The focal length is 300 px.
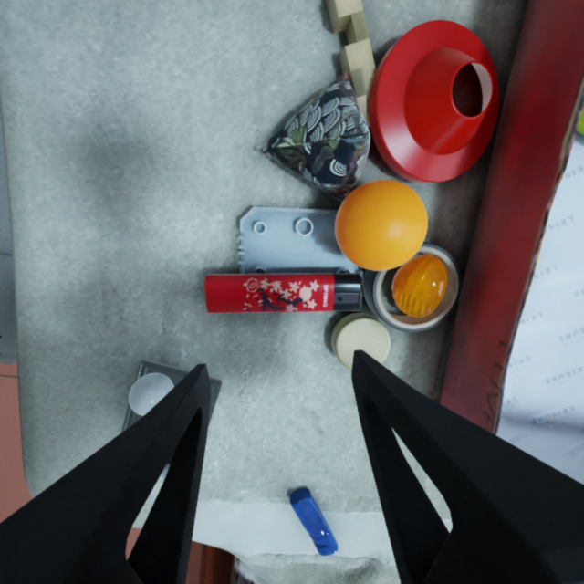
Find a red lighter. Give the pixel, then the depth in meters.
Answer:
(311,298), 0.157 meters

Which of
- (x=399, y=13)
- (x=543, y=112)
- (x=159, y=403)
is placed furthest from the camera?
(x=399, y=13)

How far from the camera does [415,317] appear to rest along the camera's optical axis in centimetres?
16.9

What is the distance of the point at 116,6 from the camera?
0.465 ft

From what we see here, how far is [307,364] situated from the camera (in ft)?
0.608

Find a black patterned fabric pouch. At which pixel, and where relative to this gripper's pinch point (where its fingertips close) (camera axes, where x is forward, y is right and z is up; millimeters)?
(340,132), offset (7, 24, 93)

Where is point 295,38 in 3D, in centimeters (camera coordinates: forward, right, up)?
(14.8, 0.2, 12.4)

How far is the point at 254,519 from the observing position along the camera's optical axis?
21.0 centimetres

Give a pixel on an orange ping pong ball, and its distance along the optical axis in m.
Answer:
[366, 216], 0.124 m

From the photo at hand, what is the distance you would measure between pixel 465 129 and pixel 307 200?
79mm

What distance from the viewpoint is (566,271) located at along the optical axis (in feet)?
0.557

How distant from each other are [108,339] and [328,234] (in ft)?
0.457

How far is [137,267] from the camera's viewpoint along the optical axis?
168mm

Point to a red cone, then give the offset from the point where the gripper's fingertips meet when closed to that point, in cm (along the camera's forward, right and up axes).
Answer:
(428, 135), offset (2.6, 6.7, 10.2)

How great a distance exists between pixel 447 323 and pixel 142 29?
0.223 metres

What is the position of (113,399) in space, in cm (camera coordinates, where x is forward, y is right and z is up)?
(18.3, -10.7, -6.4)

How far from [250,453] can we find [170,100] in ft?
0.680

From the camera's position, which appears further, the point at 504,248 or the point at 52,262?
the point at 52,262

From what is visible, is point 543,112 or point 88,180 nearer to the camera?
point 543,112

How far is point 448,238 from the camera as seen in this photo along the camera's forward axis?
0.570ft

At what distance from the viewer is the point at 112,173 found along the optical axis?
0.517 feet
